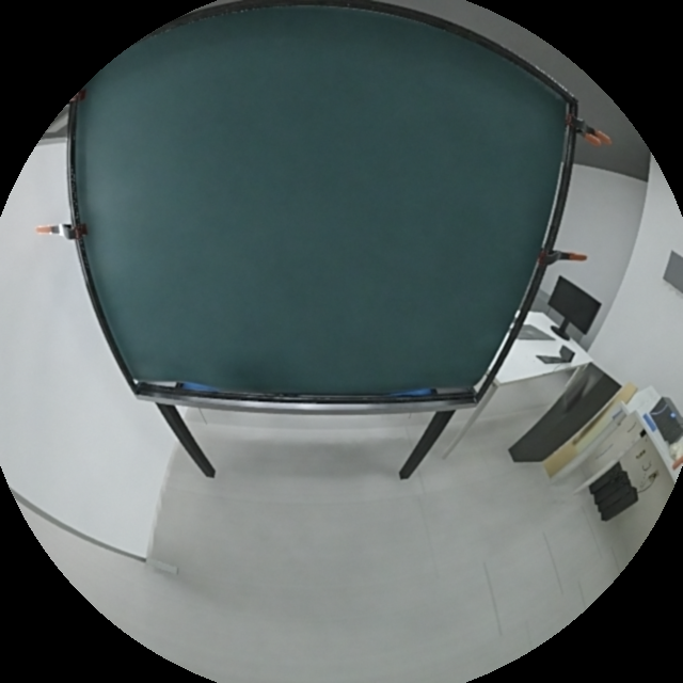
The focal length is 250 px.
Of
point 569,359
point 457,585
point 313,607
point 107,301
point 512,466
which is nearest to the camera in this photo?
point 107,301

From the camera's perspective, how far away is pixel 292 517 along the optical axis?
1.022m

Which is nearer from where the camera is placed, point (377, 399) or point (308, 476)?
point (377, 399)

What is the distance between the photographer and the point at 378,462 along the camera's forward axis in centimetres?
133.2

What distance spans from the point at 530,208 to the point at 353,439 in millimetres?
1436

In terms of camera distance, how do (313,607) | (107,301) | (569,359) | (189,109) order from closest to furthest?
(189,109)
(107,301)
(313,607)
(569,359)

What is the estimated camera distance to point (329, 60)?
239 millimetres

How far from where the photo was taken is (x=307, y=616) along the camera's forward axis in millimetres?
603

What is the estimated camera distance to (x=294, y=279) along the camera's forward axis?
0.501 metres

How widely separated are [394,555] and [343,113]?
5.146 feet

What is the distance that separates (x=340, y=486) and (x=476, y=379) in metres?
0.910

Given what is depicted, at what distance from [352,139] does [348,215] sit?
150 mm

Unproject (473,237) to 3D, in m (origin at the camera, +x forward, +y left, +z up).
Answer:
(0.465, -0.290, 0.229)

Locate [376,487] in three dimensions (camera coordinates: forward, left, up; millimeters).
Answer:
(1202, -190, -797)

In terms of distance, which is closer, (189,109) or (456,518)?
(189,109)

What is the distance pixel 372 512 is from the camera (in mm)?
1077

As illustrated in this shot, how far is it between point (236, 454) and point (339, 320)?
3.810ft

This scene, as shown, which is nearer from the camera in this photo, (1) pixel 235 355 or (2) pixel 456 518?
(1) pixel 235 355

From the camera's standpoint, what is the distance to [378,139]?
0.346 m

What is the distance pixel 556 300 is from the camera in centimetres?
137.7

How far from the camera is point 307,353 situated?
623 millimetres

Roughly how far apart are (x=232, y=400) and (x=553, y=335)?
77.63 inches

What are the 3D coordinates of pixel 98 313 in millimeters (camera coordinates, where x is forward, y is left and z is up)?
(454, 667, 78)
